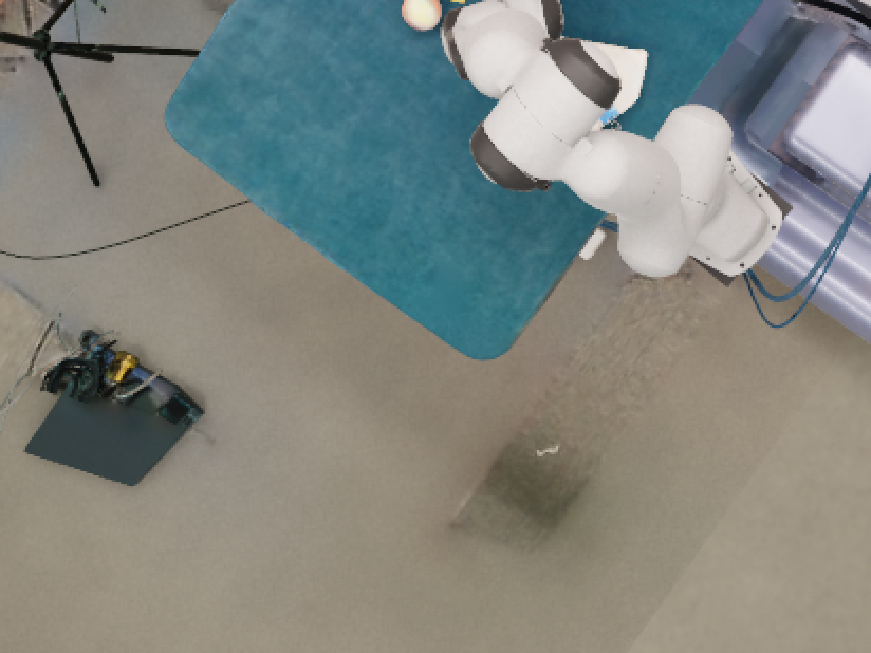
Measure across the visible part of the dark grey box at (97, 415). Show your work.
Actual size: about 25.5 cm
Opposite edges: (63, 392), (160, 458)
Size in the image = sqrt((160 - 63)^2 + (458 - 392)^2) = 117 px
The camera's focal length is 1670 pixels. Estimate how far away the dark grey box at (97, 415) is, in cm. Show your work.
Depth = focal length * actual size / size in the image = 1670 * 25.5 / 117 = 364.0 cm
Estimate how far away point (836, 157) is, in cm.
270.3
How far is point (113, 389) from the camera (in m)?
3.587
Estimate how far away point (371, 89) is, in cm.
279.2
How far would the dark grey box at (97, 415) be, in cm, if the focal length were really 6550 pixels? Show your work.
Depth = focal length * actual size / size in the image = 6550 * 25.5 / 117 = 1427.6 cm
